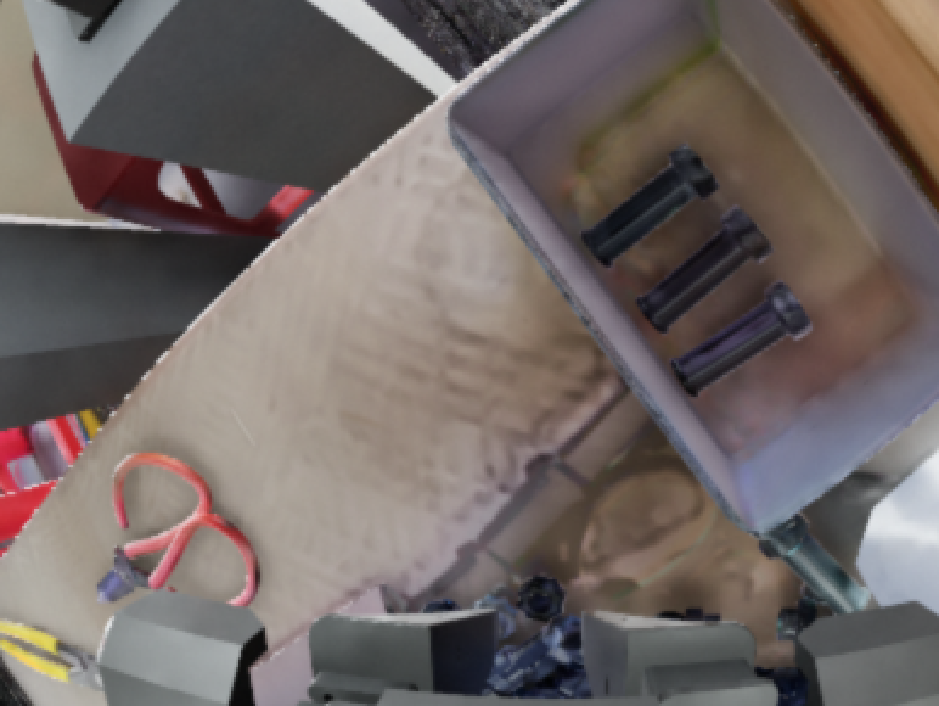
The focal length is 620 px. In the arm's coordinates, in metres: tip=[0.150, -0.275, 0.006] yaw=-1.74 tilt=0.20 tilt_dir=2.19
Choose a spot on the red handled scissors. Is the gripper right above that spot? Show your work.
Red handled scissors: pixel (130, 578)
Spot straight below the gripper: (558, 567)
Offset right in the picture ≈ -0.224 m
Offset up in the picture ≈ -0.046 m
Picture right, in the arm's axes = (cos(yaw), sin(yaw)) = (cos(-1.74), sin(-1.74)) = (-0.168, -0.986)
Picture up, in the arm's axes = (-sin(yaw), cos(yaw)) = (0.986, -0.168)
Move = offset right × picture right + offset up × picture up = -0.224 × (-0.168, -0.986) + (-0.046) × (0.986, -0.168) = (-0.008, 0.229) m
Goal = tip + move = (0.150, -0.275) + (-0.008, 0.229) = (0.142, -0.046) m
Distance to move = √((-0.008)² + 0.229²) = 0.229 m
Lined up (within 0.02 m)? 0.229 ≥ 0.02, so no
